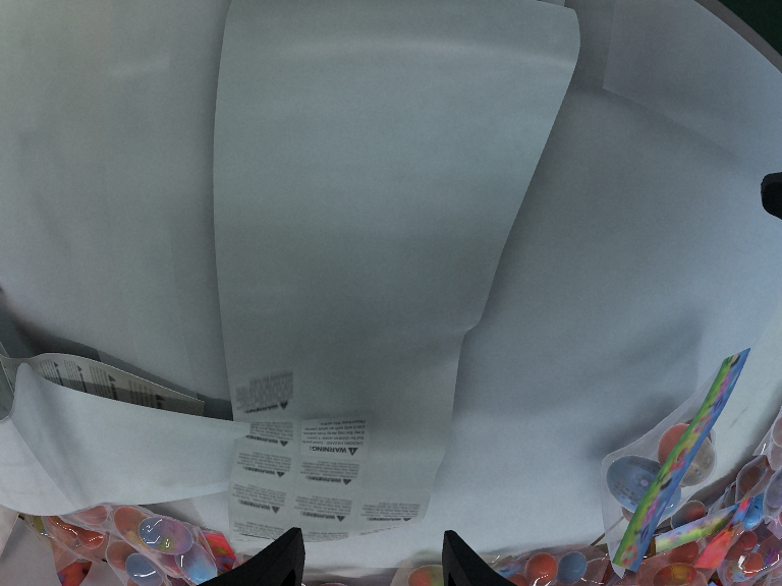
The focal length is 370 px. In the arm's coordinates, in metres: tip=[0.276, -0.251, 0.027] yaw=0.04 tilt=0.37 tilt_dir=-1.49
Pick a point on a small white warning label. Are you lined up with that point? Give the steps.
Small white warning label: pixel (330, 445)
Spot straight below the gripper: (374, 450)
Error right in the picture ≈ -0.018 m
Error up in the picture ≈ 0.003 m
Picture right, in the arm's axes = (cos(yaw), sin(yaw)) = (cos(0.04), sin(0.04)) = (0.999, 0.040)
Picture up, in the arm's axes = (-sin(yaw), cos(yaw)) = (-0.040, 0.999)
Move = error right × picture right + error up × picture up = -0.018 × (0.999, 0.040) + 0.003 × (-0.040, 0.999) = (-0.018, 0.002) m
Goal = tip + move = (0.276, -0.251) + (-0.018, 0.002) = (0.258, -0.249) m
Distance to move = √((-0.018)² + 0.002²) = 0.018 m
Lined up (within 0.02 m)? 0.018 < 0.02, so yes
